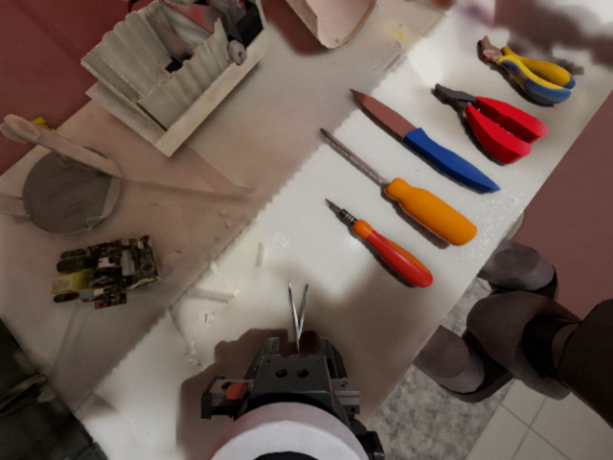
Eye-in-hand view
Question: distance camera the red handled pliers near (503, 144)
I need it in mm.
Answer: 203 millimeters

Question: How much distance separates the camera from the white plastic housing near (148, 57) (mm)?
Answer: 193 millimeters

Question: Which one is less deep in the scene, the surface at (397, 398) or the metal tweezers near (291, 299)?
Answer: the metal tweezers near (291, 299)

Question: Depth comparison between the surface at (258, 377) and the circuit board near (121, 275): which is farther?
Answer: the circuit board near (121, 275)

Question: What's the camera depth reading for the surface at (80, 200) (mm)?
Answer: 203 millimeters

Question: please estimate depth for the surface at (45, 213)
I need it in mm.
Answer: 200 millimeters

